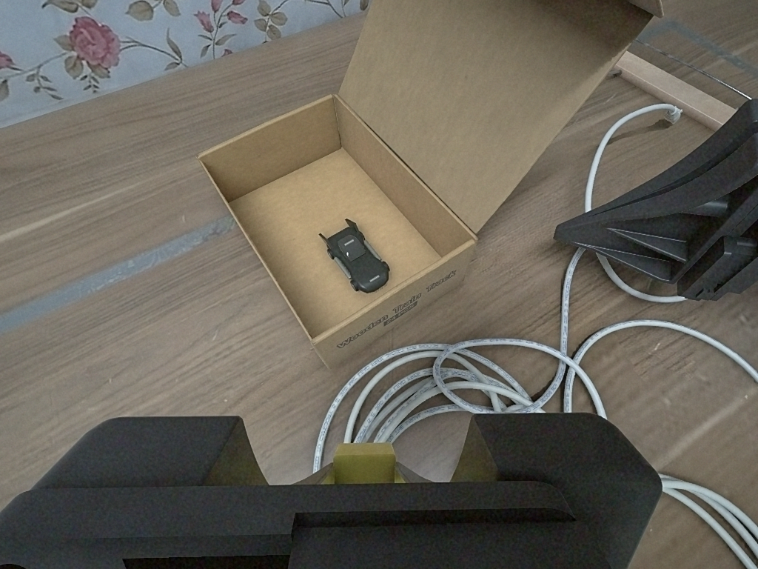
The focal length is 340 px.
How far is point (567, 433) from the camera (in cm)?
4.5
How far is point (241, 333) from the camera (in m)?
0.29
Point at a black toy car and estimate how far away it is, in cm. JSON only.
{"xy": [350, 248], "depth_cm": 29.7}
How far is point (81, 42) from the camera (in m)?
0.38
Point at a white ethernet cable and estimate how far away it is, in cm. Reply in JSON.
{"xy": [426, 386], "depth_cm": 25.0}
